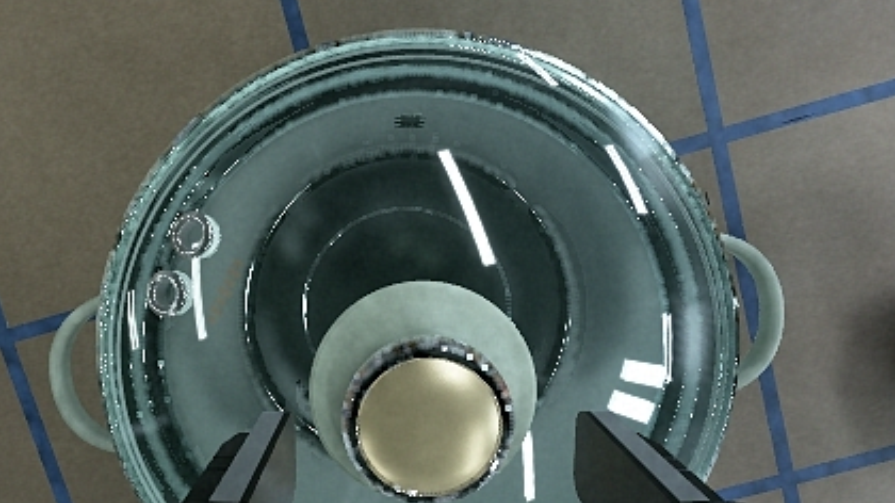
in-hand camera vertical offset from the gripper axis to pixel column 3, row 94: 0.128 m up
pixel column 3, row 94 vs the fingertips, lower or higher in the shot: Higher
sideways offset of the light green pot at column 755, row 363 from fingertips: 0.144 m right
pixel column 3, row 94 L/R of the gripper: Left
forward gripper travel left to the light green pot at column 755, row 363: 0.084 m
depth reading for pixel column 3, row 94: 0.303 m
